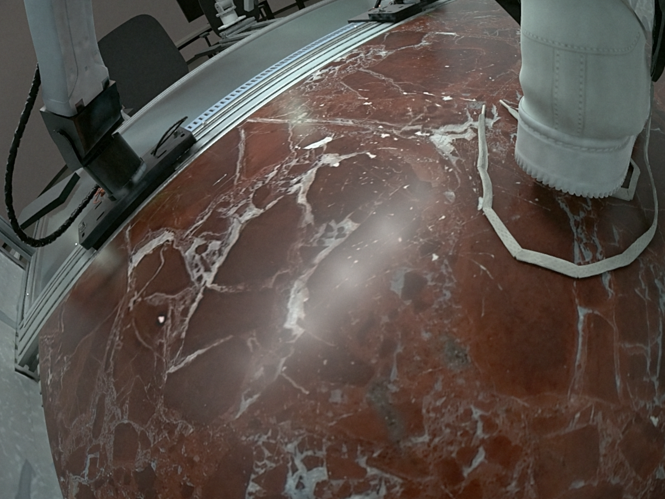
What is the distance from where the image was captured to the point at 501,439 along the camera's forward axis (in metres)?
0.105

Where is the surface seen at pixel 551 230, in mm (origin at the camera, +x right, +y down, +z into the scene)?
(131, -12, 154)

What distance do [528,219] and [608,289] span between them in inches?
2.59

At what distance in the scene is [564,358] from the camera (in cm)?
11.4

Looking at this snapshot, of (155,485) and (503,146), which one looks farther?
(503,146)

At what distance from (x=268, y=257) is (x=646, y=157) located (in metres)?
0.283

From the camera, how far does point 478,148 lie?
0.210 metres

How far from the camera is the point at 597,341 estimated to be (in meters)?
0.111

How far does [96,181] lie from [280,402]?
33.3 cm

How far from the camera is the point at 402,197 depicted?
20.4 cm

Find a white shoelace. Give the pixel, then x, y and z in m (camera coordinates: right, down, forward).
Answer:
(573, 272), at (0.130, 0.012, 0.132)

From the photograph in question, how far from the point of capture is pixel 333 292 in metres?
0.178

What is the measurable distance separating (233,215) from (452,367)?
0.201 meters

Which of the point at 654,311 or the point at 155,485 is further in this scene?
the point at 155,485

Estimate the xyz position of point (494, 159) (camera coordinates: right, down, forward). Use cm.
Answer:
(11.8, -6.5, 19.9)

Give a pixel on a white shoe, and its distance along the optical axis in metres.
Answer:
[579,70], 0.085 metres

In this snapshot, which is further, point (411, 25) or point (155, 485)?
point (411, 25)

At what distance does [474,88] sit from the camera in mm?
261

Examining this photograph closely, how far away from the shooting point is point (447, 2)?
0.501 metres
